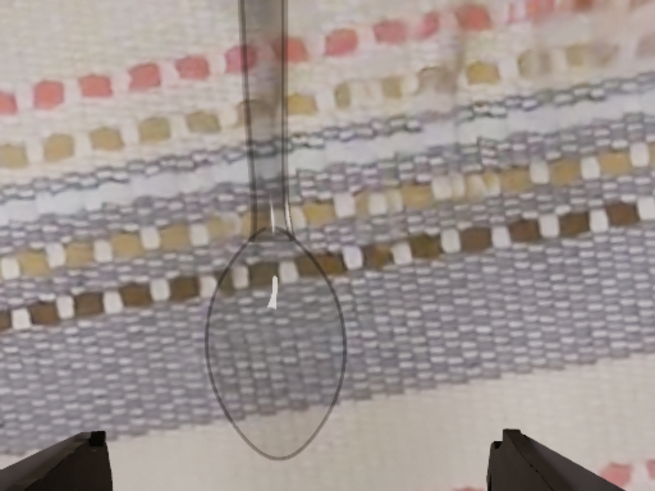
Kindly provide the distance between the spot at (104,485) and the clear plastic spoon at (268,274). -> 9.1 cm
The clear plastic spoon at (268,274) is how far from the camera? -> 20.4 cm
Tell me the distance from the camera to the spot at (39,477). -> 9.6 cm
Depth estimate for the spot at (490,457), please. -> 12.6 cm
Distance of the spot at (65,457) from the lens? -> 10.4 cm
is the spot at (81,472) closer than 8 cm to the camera -> no
